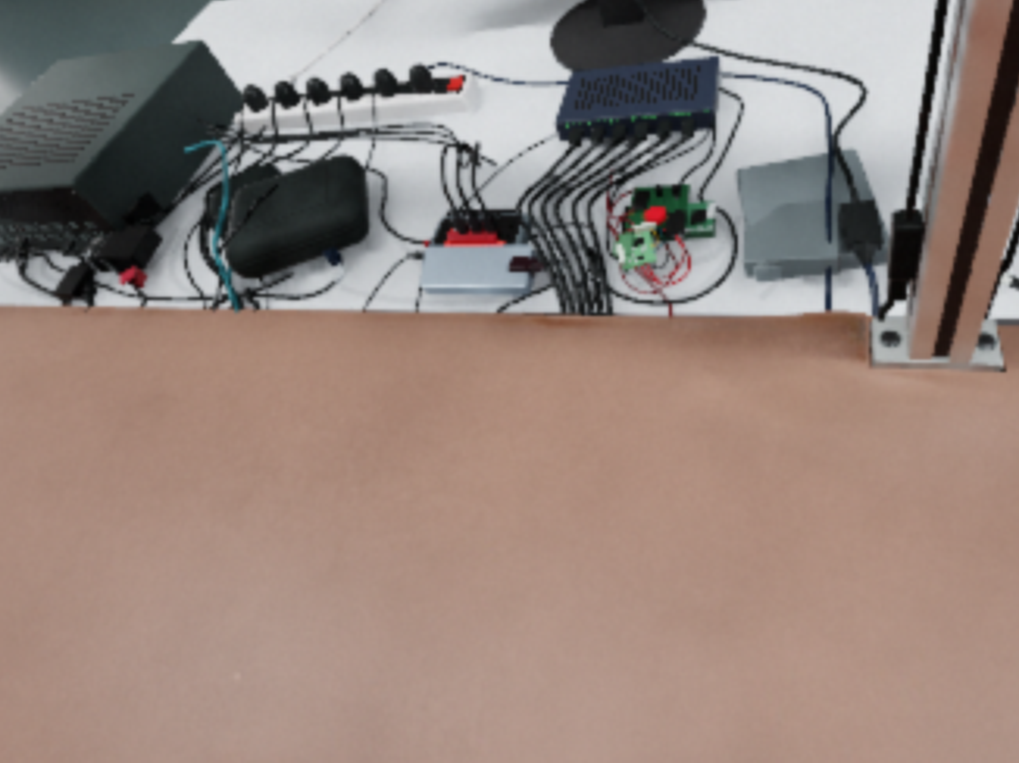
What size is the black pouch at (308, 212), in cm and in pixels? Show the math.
Real size: about 14.7 cm
Opposite edges: (228, 241), (368, 191)
Apparent size = sqrt((368 - 228)^2 + (241 - 191)^2) = 149 px
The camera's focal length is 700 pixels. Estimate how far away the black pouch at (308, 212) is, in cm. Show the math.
Depth = focal length * real size / apparent size = 700 * 14.7 / 149 = 69.1 cm
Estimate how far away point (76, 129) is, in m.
0.85
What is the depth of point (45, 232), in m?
0.85
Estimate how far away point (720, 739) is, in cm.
38.7
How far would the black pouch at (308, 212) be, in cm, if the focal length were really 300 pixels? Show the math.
Depth = focal length * real size / apparent size = 300 * 14.7 / 149 = 29.6 cm
